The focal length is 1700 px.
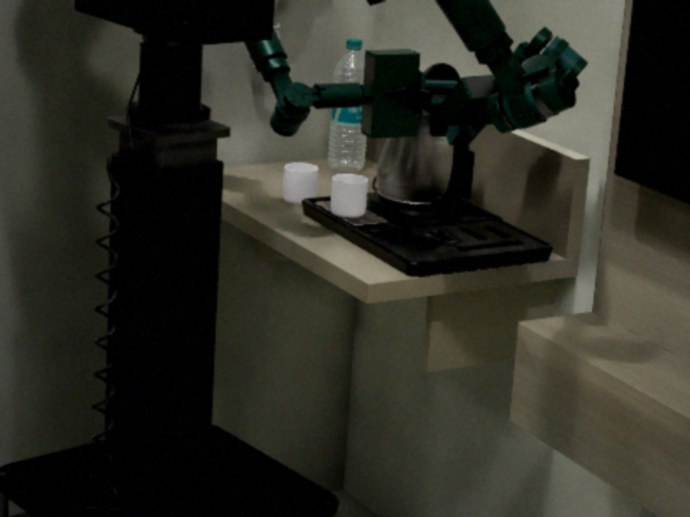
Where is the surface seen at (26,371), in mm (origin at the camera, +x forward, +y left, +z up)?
(3418, 638, -226)

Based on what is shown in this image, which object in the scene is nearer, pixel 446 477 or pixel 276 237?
pixel 276 237

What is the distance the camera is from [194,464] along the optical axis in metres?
2.91

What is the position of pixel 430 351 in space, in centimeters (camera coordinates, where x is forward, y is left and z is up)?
(300.4, -15.2, -16.4)

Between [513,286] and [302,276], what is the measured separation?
74.2 cm

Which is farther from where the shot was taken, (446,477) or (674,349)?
(446,477)

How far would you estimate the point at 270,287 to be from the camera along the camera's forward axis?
365.1 centimetres

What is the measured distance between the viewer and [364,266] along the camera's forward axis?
9.601 feet

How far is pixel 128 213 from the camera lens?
2732 mm

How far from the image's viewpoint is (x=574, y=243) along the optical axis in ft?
9.97

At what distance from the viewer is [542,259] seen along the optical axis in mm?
3007

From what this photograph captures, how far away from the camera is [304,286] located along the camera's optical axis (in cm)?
369.3

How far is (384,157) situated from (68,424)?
90.6cm

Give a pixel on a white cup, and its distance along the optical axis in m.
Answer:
[301, 188], 3.259 m

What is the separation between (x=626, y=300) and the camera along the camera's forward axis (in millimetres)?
2805

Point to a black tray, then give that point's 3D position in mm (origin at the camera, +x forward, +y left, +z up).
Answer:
(462, 234), at (3053, -211, 43)

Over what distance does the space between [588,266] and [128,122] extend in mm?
876

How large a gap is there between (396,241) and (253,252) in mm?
603

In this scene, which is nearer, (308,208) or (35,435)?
(308,208)
